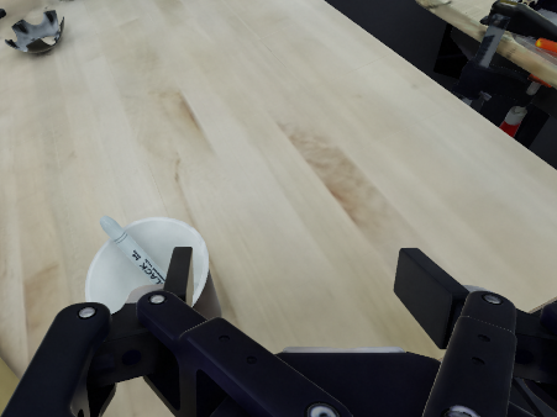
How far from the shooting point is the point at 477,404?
73mm

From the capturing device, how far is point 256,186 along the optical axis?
1.348 ft

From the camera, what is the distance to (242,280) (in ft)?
1.150

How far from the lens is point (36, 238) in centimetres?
39.9

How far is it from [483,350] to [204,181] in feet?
1.198

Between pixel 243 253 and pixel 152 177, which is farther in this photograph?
pixel 152 177

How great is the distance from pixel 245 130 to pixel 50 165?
10.58 inches

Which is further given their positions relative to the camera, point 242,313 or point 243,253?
point 243,253

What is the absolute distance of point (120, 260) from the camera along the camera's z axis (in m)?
0.275

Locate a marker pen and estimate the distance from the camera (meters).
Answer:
[110, 225], 0.248 meters

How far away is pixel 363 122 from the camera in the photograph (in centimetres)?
44.9

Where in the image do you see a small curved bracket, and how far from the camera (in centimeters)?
(35,36), 65.2 centimeters

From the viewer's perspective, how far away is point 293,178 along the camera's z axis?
0.413 meters

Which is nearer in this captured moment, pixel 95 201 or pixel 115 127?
pixel 95 201

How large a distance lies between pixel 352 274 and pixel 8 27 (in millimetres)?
847

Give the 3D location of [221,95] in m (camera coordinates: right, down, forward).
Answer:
(-0.081, -0.158, 0.504)

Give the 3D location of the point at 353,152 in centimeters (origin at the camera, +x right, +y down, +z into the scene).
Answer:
(8.2, -6.3, 42.5)

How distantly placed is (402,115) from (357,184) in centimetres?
11.4

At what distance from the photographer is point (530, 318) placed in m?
0.120
